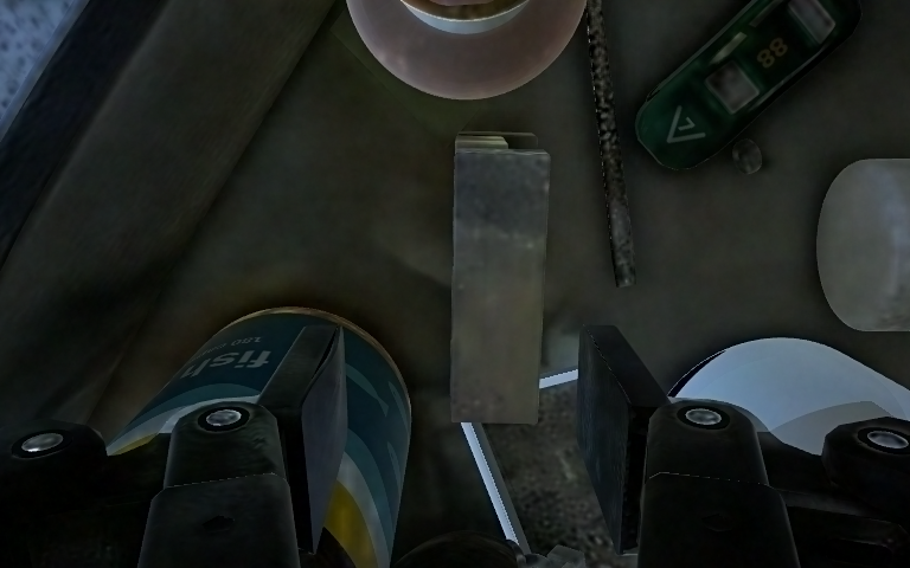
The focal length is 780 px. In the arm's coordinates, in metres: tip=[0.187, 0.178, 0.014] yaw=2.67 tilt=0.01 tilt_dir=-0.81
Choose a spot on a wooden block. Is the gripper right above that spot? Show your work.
Wooden block: pixel (493, 249)
Where the gripper would land: (461, 274)
Error right in the image ≈ 0.008 m
Error up in the image ≈ 0.008 m
Image right, in the arm's axes = (cos(yaw), sin(yaw)) = (cos(2.67), sin(2.67)) = (-0.891, 0.454)
Image up, in the arm's axes = (-sin(yaw), cos(yaw)) = (-0.454, -0.891)
Move = error right × image right + error up × image up = 0.008 × (-0.891, 0.454) + 0.008 × (-0.454, -0.891) = (-0.011, -0.003) m
New position = tip + move = (0.187, 0.178) + (-0.011, -0.003) = (0.176, 0.175) m
Length of the move = √((-0.011)² + (-0.003)²) = 0.011 m
Lined up (within 0.02 m)? 0.011 < 0.02, so yes
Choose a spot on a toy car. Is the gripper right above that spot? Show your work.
Toy car: pixel (715, 90)
Where the gripper would land: (461, 274)
Error right in the image ≈ 0.076 m
Error up in the image ≈ 0.048 m
Image right, in the arm's axes = (cos(yaw), sin(yaw)) = (cos(2.67), sin(2.67)) = (-0.891, 0.454)
Image up, in the arm's axes = (-sin(yaw), cos(yaw)) = (-0.454, -0.891)
Move = error right × image right + error up × image up = 0.076 × (-0.891, 0.454) + 0.048 × (-0.454, -0.891) = (-0.090, -0.008) m
New position = tip + move = (0.187, 0.178) + (-0.090, -0.008) = (0.097, 0.170) m
Length of the move = √((-0.090)² + (-0.008)²) = 0.090 m
Lined up (within 0.02 m)? 0.090 ≥ 0.02, so no
